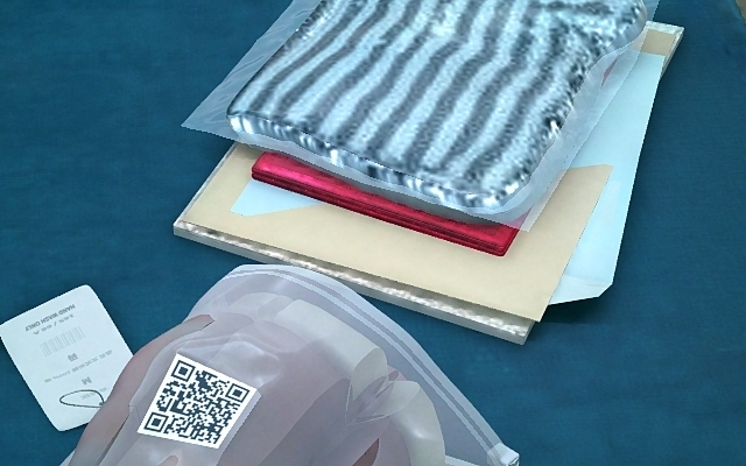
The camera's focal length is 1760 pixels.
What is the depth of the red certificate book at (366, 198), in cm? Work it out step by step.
Actual size: about 15.9 cm
Endpoints: (254, 163), (511, 244)
Size in the image = sqrt((511 - 254)^2 + (244 - 163)^2) = 269 px
Distance = focal length * actual size / size in the image = 1760 * 15.9 / 269 = 104.0 cm
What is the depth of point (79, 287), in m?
0.959
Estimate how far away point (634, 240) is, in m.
1.027
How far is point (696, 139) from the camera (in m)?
1.099
